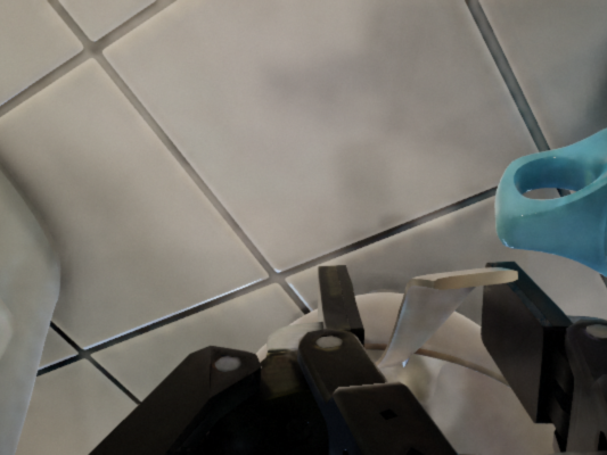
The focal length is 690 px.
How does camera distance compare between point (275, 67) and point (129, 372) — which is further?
point (129, 372)

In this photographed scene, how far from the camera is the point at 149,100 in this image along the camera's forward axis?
9.15 inches

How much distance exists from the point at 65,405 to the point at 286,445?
0.265 metres

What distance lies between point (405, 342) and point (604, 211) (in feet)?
0.182

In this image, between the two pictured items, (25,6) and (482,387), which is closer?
(25,6)

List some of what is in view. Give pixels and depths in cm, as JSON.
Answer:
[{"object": "spoon", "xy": [429, 299], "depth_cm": 13.6}]

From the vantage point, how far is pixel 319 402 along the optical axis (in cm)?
11.0

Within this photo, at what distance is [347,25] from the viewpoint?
208 millimetres

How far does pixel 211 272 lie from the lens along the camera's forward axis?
0.279 metres

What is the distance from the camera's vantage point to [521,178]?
7.28 inches

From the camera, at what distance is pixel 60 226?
10.77 inches

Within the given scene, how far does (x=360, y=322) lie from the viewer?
135mm

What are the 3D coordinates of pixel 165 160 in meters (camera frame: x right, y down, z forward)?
(-0.050, -0.024, 0.247)

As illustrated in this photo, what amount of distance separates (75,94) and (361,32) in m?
0.101

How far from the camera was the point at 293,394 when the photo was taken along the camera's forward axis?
0.118 metres

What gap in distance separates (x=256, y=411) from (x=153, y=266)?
0.572 ft

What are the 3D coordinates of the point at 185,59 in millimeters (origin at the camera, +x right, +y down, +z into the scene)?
(-38, -55, 221)
